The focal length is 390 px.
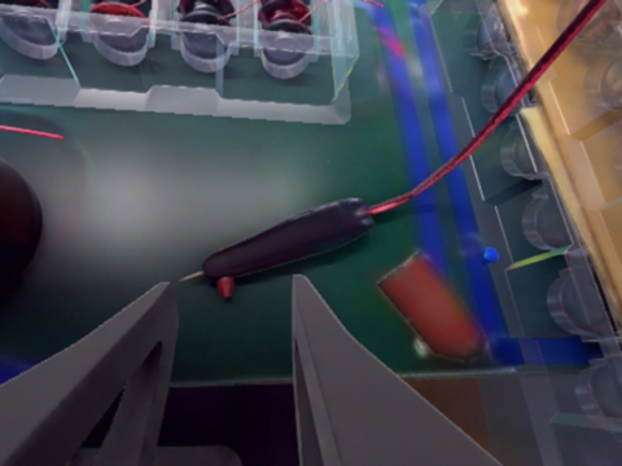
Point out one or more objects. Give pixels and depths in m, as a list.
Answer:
- yellow strip (541, 141): 0.265 m
- orange-red block (438, 306): 0.261 m

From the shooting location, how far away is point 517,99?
0.710 feet

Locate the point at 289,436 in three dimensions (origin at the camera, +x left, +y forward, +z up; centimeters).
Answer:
(4.9, 89.0, -46.4)

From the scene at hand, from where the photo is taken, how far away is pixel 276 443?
0.879 m

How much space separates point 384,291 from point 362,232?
41 mm

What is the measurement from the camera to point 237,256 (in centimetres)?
22.9

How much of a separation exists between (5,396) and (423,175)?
0.923 feet

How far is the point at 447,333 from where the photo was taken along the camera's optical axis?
25.6 cm

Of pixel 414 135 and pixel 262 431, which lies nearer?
pixel 414 135

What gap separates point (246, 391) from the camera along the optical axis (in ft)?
2.948

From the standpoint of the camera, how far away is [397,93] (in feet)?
1.033

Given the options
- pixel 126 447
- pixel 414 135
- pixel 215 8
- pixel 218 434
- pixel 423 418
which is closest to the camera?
pixel 423 418

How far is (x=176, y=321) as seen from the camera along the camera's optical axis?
0.336 ft

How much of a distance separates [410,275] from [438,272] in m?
0.021

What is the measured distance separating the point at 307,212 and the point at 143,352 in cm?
17.7

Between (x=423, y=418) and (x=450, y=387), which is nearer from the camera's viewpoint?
(x=423, y=418)

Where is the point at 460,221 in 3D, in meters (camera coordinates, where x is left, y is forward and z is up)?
(-0.106, 0.289, 0.008)

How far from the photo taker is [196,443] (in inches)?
33.05
